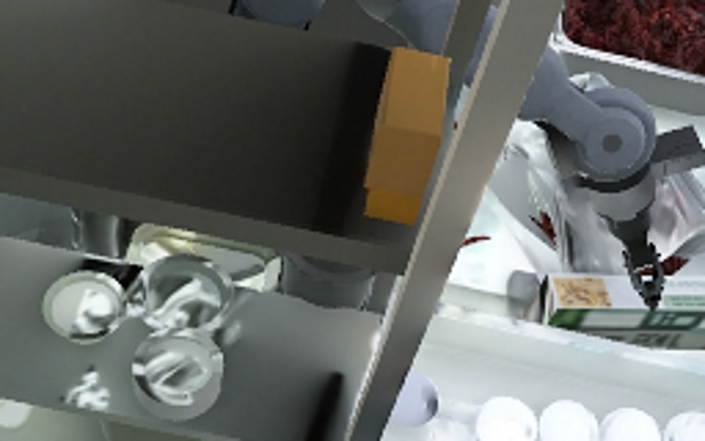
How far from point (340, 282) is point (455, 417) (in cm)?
26.3

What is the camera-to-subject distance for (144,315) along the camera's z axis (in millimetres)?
985

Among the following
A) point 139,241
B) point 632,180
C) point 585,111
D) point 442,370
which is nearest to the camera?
point 585,111

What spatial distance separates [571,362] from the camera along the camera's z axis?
1.209 meters

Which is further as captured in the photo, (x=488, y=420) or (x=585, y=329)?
(x=585, y=329)

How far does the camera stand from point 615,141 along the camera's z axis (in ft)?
3.086

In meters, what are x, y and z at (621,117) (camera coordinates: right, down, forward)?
(0.256, -0.098, 0.937)

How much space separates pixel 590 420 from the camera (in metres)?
1.138

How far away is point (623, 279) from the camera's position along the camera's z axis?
4.051ft

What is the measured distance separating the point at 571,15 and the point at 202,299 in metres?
0.863

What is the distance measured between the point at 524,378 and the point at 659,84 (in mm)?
602

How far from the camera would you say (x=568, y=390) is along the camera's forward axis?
1222 millimetres

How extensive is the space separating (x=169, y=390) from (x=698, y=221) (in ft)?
2.419

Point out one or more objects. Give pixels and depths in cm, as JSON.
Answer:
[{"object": "metal bowl", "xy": [183, 285], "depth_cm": 103.1}, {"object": "small round container", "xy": [188, 354], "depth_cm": 96.8}, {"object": "orange block", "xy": [395, 147], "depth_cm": 68.0}]

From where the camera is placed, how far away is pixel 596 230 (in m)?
1.269

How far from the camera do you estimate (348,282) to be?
40.44 inches

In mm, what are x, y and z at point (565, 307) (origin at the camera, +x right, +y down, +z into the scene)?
(261, 107, 1190)

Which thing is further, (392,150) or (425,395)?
(425,395)
